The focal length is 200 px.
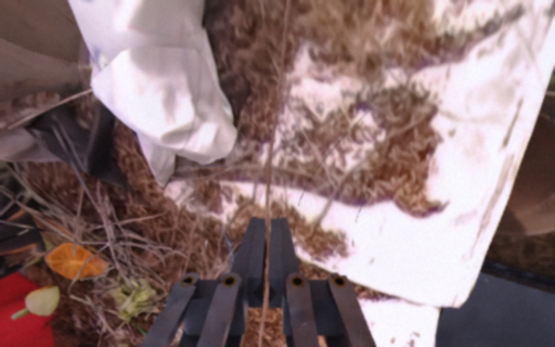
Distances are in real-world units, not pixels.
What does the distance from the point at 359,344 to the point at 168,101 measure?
0.607ft

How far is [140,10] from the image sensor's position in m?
0.152

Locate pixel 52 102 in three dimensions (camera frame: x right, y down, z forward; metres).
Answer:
(-0.248, -0.078, 0.222)

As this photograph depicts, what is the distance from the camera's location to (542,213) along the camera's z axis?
58.0cm

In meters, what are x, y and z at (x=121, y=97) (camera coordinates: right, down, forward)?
(-0.108, -0.053, 0.140)

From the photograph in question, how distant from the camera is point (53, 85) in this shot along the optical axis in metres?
0.247

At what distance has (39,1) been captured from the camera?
0.221 meters

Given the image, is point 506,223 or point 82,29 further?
point 506,223

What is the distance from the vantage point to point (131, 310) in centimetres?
29.1

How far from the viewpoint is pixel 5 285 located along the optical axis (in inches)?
14.80

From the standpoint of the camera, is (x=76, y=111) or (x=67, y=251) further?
(x=67, y=251)

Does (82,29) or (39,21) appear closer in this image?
(82,29)

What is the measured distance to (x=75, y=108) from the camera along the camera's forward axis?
23.2 cm

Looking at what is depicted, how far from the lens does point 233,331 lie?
96 mm

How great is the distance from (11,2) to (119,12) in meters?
0.187

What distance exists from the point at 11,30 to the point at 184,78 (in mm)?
237

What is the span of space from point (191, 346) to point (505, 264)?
855mm
